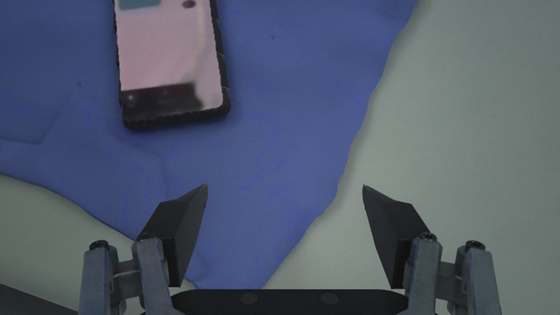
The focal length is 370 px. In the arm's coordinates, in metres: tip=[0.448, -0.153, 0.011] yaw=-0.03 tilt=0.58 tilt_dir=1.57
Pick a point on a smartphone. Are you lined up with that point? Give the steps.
Smartphone: pixel (182, 46)
Spot straight below the gripper: (285, 200)
Offset right in the picture ≈ -0.071 m
Offset up in the picture ≈ 0.106 m
Picture right, in the arm's axes = (cos(yaw), sin(yaw)) = (cos(-0.03), sin(-0.03)) = (1.000, -0.030)
Picture up, in the arm's axes = (-sin(yaw), cos(yaw)) = (0.030, 1.000)
Move = offset right × picture right + offset up × picture up = -0.071 × (1.000, -0.030) + 0.106 × (0.030, 1.000) = (-0.068, 0.108) m
New position = tip + move = (0.448, -0.153) + (-0.068, 0.108) = (0.380, -0.045) m
Length of the move = √((-0.068)² + 0.108²) = 0.128 m
Lined up (within 0.02 m)? 0.128 ≥ 0.02, so no
